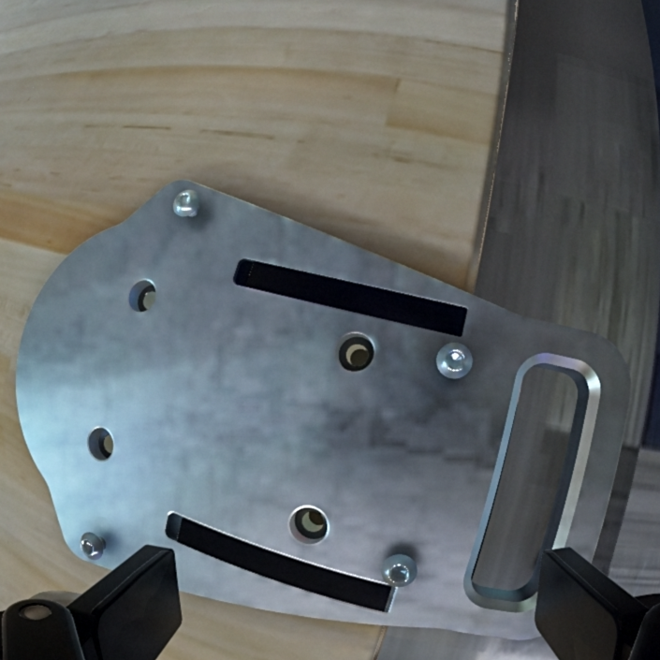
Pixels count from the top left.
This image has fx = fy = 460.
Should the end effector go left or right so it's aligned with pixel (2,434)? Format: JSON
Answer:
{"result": "left"}
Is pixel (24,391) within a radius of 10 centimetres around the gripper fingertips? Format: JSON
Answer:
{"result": false}
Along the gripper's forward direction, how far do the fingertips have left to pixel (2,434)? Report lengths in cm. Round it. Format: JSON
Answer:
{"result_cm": 10}
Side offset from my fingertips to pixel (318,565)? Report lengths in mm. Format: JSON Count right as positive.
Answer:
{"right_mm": -16}
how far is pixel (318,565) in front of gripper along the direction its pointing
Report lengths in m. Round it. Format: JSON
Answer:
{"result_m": 0.06}
